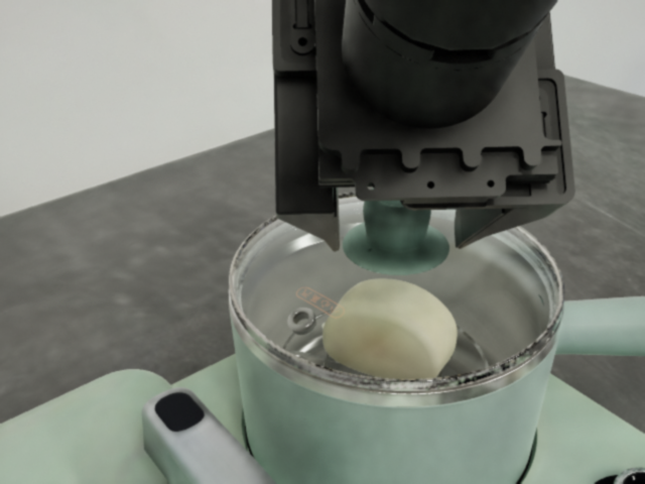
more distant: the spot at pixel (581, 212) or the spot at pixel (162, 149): spot at pixel (162, 149)
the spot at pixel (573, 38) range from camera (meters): 1.208
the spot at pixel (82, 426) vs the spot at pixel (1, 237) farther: spot at pixel (1, 237)
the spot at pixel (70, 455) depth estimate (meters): 0.322
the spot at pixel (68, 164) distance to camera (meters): 0.720
